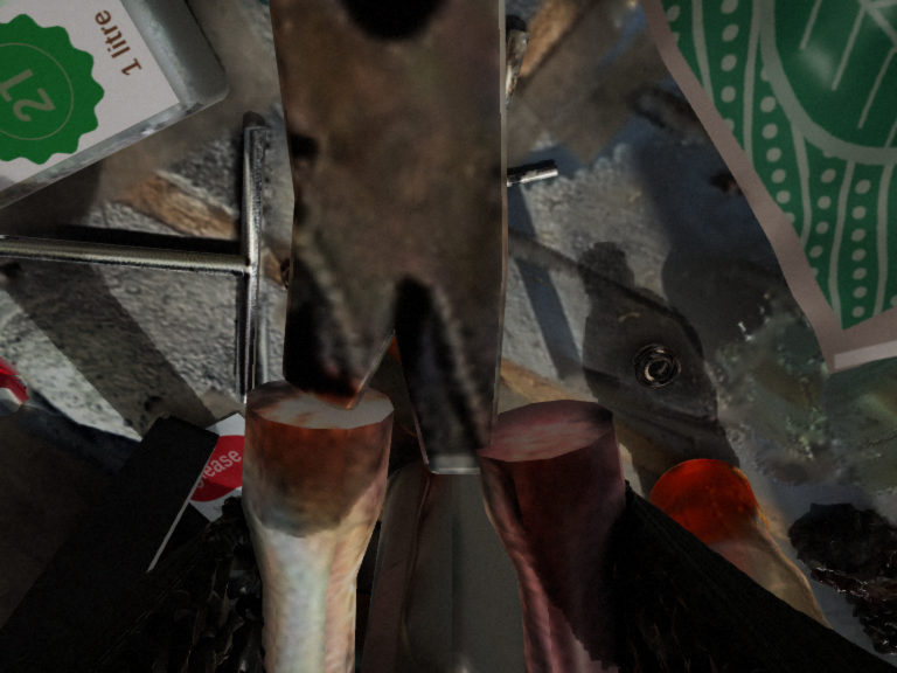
Operator: Tell me if the ball bearing seen at (668,373) would slide into a 6 centimeters opening without touching the sides.
A. Yes B. No
Robot: A.
Operator: What is the distance between the camera and the ball bearing seen at (668,373)?
A. 42.3 centimeters B. 72.1 centimeters
Robot: A.
